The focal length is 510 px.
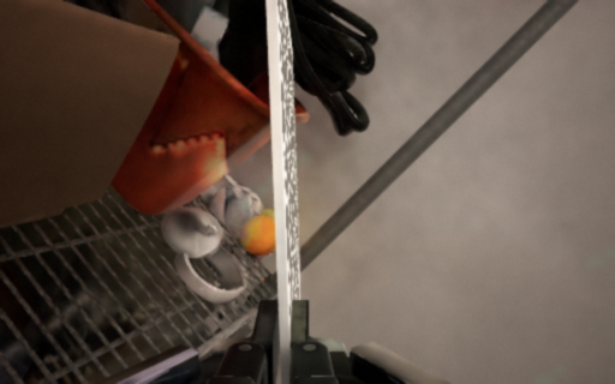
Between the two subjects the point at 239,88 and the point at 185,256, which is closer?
the point at 239,88

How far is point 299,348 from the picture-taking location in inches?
5.98

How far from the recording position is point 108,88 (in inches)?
13.84

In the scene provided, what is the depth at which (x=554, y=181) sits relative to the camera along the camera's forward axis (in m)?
0.642

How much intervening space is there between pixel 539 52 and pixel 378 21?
0.214 metres

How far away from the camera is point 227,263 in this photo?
58.9 centimetres

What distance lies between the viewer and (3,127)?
0.283m

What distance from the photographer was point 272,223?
69.8 cm

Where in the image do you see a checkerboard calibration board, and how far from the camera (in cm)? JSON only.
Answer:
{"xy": [280, 187], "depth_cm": 14.9}

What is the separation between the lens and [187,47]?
1.628 feet

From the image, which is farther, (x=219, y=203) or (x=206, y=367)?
(x=219, y=203)

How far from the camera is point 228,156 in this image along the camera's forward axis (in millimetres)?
546

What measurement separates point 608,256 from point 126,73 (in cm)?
58.9

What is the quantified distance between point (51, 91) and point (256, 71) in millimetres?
353

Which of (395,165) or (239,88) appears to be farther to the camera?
(395,165)

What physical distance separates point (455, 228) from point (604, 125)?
8.64 inches

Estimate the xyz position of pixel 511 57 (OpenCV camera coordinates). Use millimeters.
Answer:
(229, -152, 569)

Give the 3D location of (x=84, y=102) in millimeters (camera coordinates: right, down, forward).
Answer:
(-148, -59, 336)
